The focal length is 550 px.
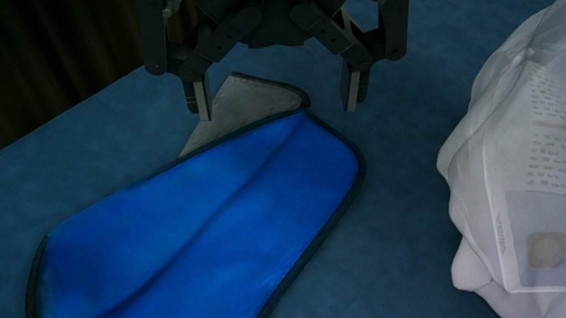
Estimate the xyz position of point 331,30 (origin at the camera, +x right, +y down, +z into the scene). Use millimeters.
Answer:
(26, -68, 289)

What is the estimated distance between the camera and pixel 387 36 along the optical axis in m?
0.302

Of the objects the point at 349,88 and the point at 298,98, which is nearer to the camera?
the point at 349,88

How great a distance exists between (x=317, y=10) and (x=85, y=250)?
11.41 inches

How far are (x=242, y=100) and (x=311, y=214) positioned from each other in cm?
14.4

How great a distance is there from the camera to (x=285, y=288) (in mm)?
436

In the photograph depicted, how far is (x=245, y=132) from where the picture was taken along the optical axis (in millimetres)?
519

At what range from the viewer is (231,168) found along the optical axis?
49.3cm

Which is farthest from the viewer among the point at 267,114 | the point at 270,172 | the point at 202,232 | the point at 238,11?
the point at 267,114

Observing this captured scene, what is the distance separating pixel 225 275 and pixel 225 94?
0.638 ft

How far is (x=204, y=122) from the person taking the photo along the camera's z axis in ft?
1.741

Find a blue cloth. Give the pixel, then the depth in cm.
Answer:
(183, 224), 45.9 cm

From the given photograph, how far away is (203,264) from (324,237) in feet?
0.340

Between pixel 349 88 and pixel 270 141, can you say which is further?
pixel 270 141

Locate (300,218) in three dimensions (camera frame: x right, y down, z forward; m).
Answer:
(0.015, 0.051, 0.469)

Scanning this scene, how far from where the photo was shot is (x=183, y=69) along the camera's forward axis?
12.18 inches

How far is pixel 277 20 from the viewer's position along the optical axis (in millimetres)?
288

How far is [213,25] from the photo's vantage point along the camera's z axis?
0.309 meters
